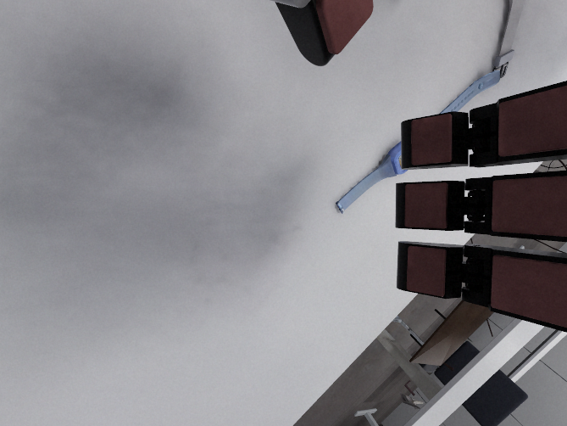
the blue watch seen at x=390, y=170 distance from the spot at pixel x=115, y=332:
0.304 metres
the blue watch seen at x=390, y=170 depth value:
0.303 metres
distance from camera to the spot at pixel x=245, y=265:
0.289 metres
